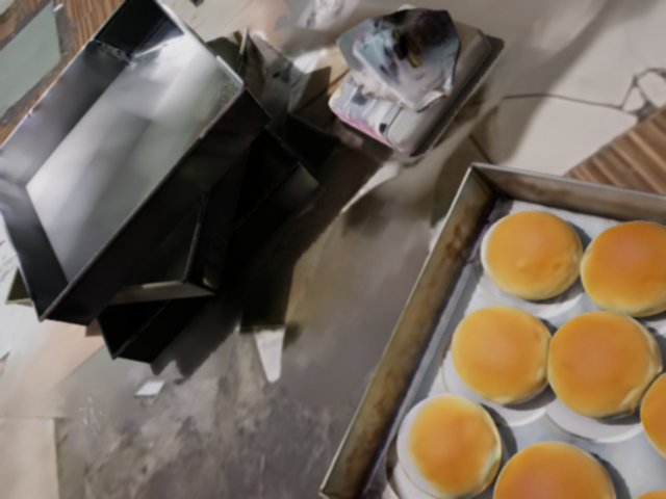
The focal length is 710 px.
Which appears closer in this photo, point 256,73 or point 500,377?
point 500,377

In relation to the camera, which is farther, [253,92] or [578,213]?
[253,92]

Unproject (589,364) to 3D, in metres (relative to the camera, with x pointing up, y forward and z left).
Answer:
(-0.110, 0.675, -0.245)

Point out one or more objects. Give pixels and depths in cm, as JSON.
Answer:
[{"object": "golden bun", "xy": [459, 440], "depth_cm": 71.0}, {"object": "metal baking tray", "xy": [143, 172], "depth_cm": 103.0}]

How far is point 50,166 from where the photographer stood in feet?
3.899

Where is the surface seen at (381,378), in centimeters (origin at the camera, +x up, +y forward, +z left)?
(-14.2, 77.8, -5.3)

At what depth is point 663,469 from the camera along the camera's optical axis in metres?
0.642

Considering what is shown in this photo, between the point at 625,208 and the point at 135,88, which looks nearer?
the point at 625,208

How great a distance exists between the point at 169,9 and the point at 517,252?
62.6 centimetres

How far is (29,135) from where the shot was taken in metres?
1.169

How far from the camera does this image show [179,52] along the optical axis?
1.110 m

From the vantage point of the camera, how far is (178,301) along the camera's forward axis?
3.365ft

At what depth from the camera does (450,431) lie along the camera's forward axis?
28.25 inches

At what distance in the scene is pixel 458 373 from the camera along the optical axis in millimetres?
761

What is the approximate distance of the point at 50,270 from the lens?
1.019 m

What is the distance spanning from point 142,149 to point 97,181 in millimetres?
95

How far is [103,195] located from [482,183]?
1.863 ft

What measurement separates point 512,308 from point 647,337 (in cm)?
13.8
